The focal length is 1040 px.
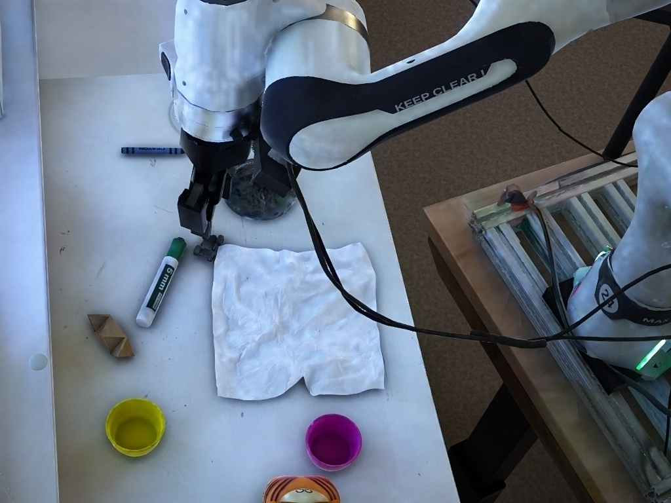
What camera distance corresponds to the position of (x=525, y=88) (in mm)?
2941

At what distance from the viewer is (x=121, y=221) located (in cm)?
125.7

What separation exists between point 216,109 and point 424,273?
5.358 feet

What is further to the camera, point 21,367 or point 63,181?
point 63,181

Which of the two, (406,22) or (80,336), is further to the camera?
(406,22)

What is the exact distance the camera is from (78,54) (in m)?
1.668

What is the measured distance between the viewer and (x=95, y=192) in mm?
1275

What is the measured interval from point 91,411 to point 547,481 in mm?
1436

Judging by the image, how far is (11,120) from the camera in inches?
48.23

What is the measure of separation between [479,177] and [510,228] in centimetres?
119.0

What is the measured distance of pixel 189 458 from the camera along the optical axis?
3.632ft

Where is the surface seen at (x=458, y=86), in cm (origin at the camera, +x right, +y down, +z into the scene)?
(10.3, -13.8, 87.3)

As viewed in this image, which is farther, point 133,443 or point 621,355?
point 621,355

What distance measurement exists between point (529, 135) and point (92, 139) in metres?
1.751

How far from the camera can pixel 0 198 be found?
116.4 cm

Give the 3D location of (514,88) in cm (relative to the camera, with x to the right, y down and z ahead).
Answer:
(50.2, -46.0, 293.6)

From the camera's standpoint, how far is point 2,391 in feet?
3.414
